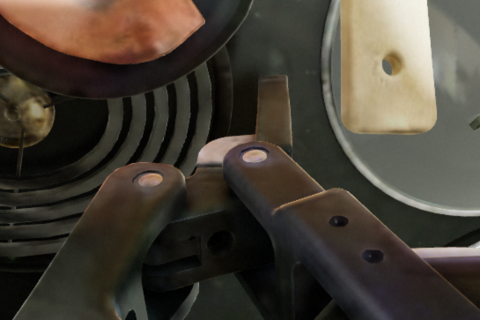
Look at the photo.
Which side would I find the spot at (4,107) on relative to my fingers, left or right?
Hmm, left.

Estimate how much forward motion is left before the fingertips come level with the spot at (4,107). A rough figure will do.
16 centimetres more.

